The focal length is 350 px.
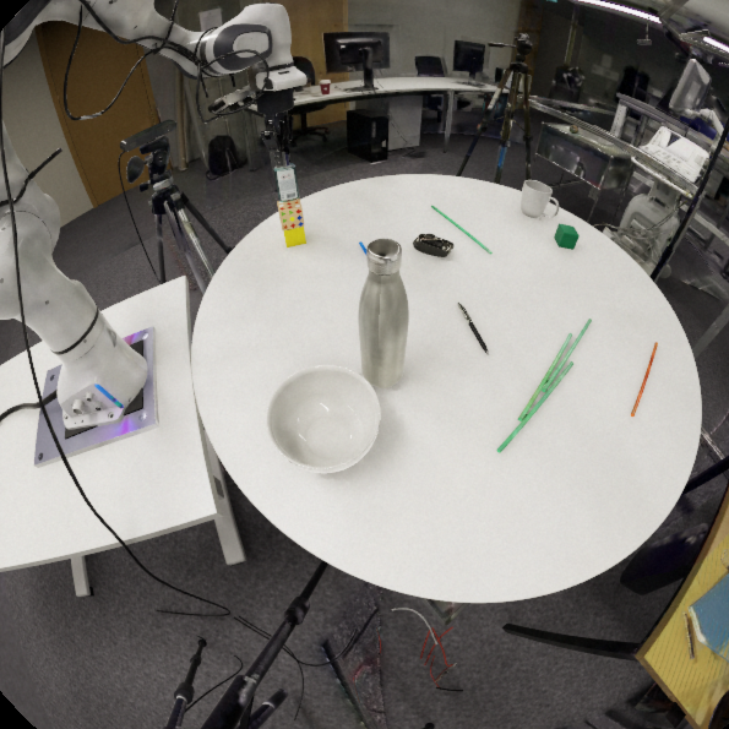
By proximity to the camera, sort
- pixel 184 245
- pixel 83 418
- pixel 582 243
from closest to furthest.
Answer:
1. pixel 83 418
2. pixel 582 243
3. pixel 184 245

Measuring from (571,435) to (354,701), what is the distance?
1.05 metres

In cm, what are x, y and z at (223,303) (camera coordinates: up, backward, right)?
(13.0, -69.1, -30.1)

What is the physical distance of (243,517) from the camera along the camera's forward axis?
111.3 centimetres

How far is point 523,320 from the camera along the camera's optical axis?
25.29 inches

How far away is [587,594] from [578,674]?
0.32 metres

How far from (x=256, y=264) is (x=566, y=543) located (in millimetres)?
823

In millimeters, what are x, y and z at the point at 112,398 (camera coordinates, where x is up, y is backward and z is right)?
(-60, -493, -441)

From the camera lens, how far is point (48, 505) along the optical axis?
1.379 feet

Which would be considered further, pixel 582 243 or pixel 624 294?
pixel 582 243

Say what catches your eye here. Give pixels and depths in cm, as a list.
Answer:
- bowl (332, 419): 51.9 cm
- metal bottle (377, 342): 45.3 cm
- white mug (529, 202): 84.9 cm

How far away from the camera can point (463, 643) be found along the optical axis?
0.83 metres

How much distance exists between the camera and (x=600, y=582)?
884 mm

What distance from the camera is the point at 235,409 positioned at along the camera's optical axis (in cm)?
54.1

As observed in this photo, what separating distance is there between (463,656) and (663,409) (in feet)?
3.10

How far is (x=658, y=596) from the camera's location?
79.0cm

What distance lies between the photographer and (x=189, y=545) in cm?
103.8

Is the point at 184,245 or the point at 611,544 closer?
the point at 611,544
